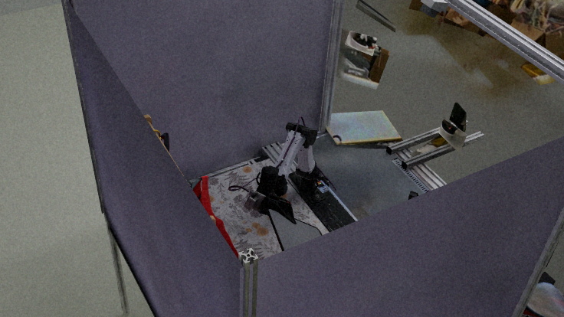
distance camera the spot at <76, 64>
Options: 2.26 m | 7.94 m | 5.22 m | 3.44 m

2.26 m

How much farther than the spot at <175, 189> is the spot at <116, 305> from the camera?
Options: 0.89 m | 5.59 m | 1.65 m | 3.03 m

1.65 m

closer to camera: the spot at <377, 255> or the spot at <453, 313>?
Options: the spot at <453, 313> | the spot at <377, 255>

the spot at <377, 255>

Tell me how far into the scene the spot at <247, 219> sits, measured from the camera.
Options: 1.79 m | 2.68 m

2.68 m

Depth to the spot at <97, 73>, please.
Options: 15.06 m | 7.67 m | 1.99 m | 3.91 m

1.99 m

